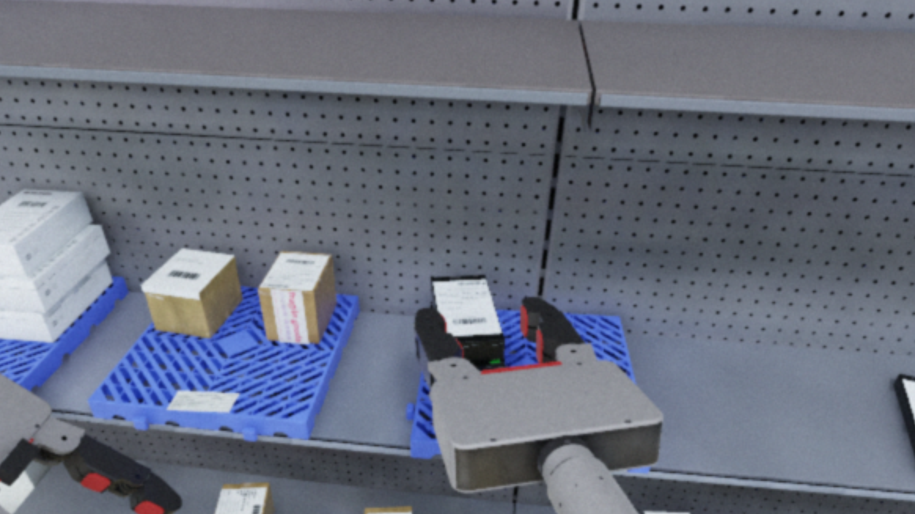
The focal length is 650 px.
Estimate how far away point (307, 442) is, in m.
0.850
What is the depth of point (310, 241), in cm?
101.6
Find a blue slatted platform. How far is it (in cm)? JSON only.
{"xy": [202, 407], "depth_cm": 84.7}
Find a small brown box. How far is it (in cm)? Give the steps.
Position in the image: (206, 294)
Endpoints: (141, 286), (243, 299)
Apparent span = √((243 − 141)² + (299 − 286)²) = 103 px
Physical span ≈ 15.6 cm
Distance = focal length × physical span ÷ apparent span = 650 × 15.6 ÷ 103 = 98.4 cm
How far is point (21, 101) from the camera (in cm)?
93.2
